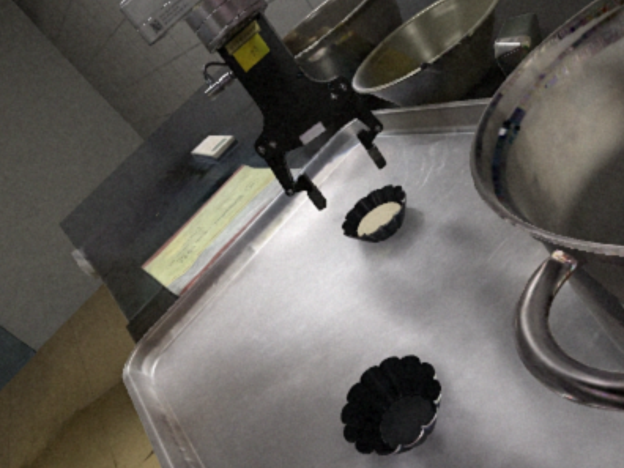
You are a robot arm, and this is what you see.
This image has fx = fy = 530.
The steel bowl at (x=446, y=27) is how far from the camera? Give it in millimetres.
approx. 636 millimetres

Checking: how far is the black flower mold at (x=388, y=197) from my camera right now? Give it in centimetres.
approx. 48.5 centimetres

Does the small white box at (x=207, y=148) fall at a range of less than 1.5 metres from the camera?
yes

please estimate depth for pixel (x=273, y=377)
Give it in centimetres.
approx. 41.6 centimetres

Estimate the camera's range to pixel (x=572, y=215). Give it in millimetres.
approx. 290 millimetres

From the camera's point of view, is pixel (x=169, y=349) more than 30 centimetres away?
yes

